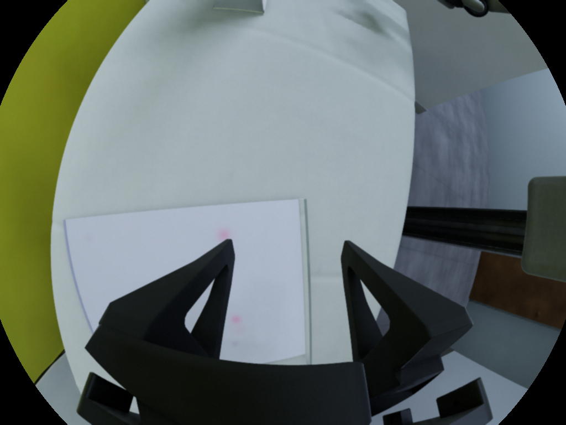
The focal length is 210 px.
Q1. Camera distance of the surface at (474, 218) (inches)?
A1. It's 14.6 inches away.

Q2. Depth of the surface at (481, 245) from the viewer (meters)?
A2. Its depth is about 0.337 meters.

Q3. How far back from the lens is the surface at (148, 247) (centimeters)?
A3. Approximately 18.7 centimeters.

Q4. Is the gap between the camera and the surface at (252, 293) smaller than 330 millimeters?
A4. yes

